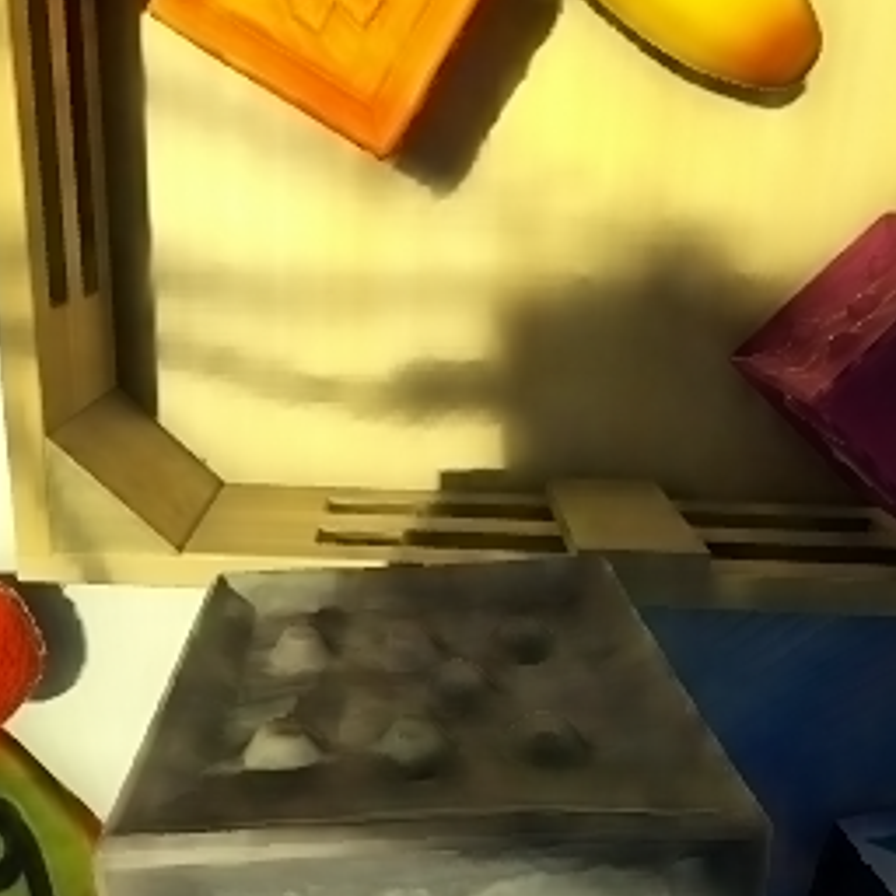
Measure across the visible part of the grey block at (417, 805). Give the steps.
Actual size ≈ 5.3 cm
Endpoints: (115, 805), (758, 805)
Apparent size = 758 - 115 = 643 px
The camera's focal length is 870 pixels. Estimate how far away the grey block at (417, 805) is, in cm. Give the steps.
Depth = focal length * actual size / apparent size = 870 * 5.3 / 643 = 7.2 cm
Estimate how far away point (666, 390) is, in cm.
23.6
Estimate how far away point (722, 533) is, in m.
0.221
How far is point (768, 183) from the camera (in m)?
0.221
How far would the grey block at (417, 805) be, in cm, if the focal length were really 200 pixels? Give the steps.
Depth = focal length * actual size / apparent size = 200 * 5.3 / 643 = 1.6 cm
